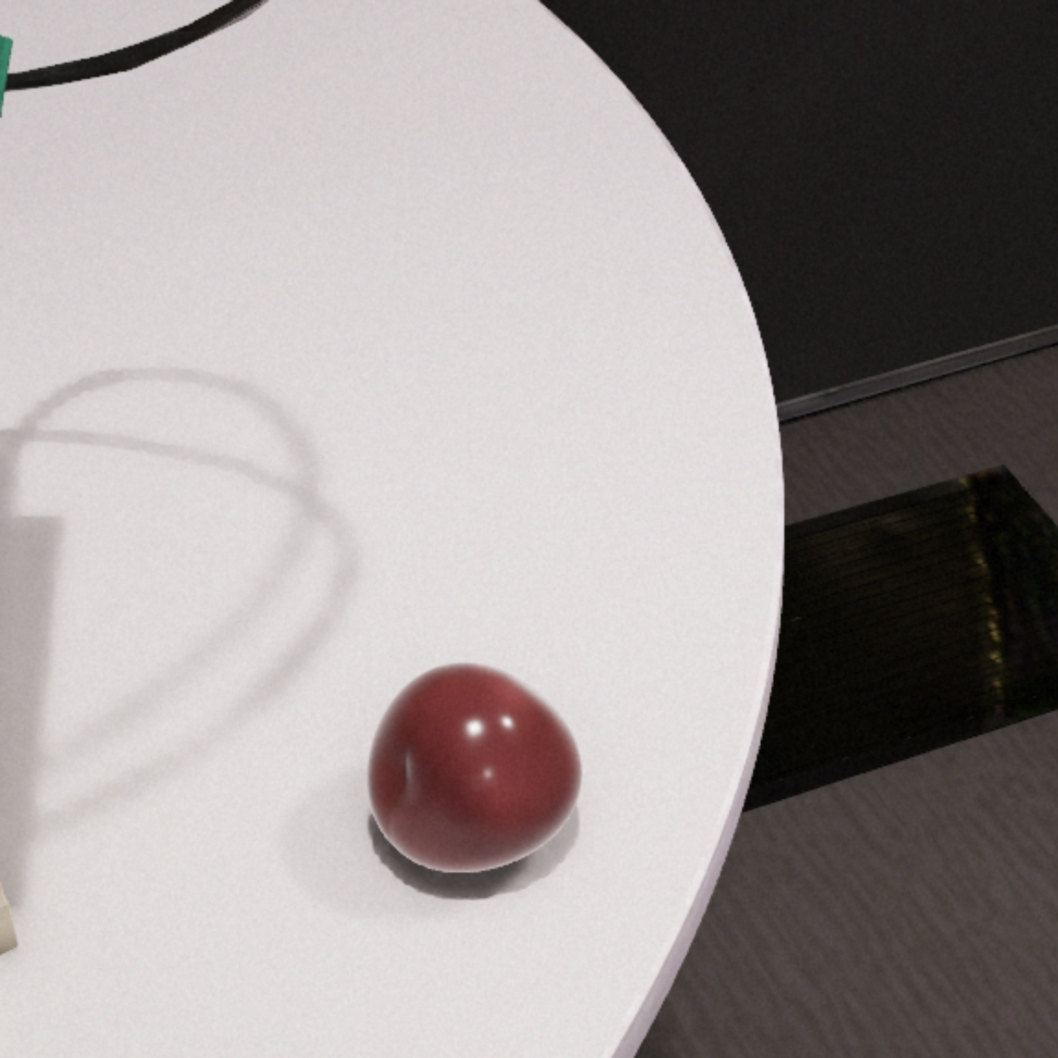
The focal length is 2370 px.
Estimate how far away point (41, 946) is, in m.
0.587
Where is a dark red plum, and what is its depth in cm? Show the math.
Location: (452, 731)
Edges: (367, 767), (582, 767)
Size in pixels = 582 - 367 = 215 px
Physical size: about 5.4 cm
Distance = focal length * physical size / size in pixels = 2370 * 5.4 / 215 = 59.5 cm
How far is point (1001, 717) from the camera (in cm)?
170.6
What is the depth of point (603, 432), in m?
0.745
